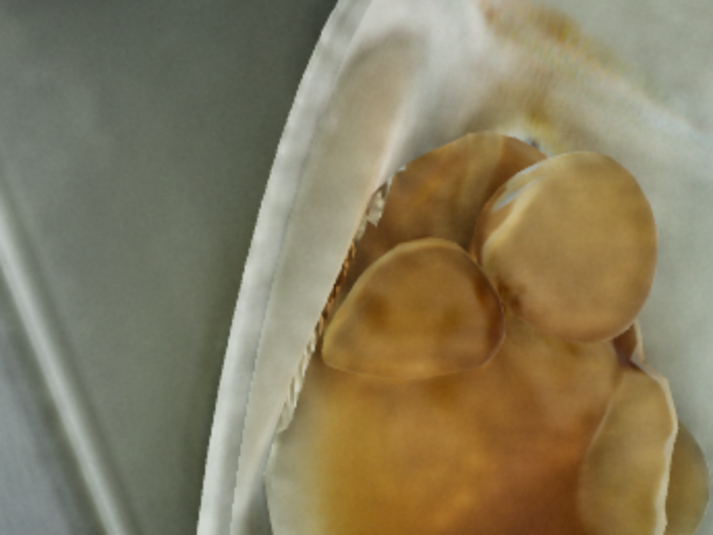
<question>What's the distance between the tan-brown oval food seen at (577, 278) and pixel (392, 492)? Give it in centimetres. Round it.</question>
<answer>4 cm</answer>
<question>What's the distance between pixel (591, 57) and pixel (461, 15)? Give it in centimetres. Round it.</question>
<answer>3 cm</answer>
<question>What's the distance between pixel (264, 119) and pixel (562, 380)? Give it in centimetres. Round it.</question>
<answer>6 cm</answer>
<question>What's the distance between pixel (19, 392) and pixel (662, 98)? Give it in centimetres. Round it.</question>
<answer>11 cm</answer>
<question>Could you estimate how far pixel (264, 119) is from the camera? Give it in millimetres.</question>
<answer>165 mm</answer>
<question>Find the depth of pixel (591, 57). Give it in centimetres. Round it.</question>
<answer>18 cm</answer>
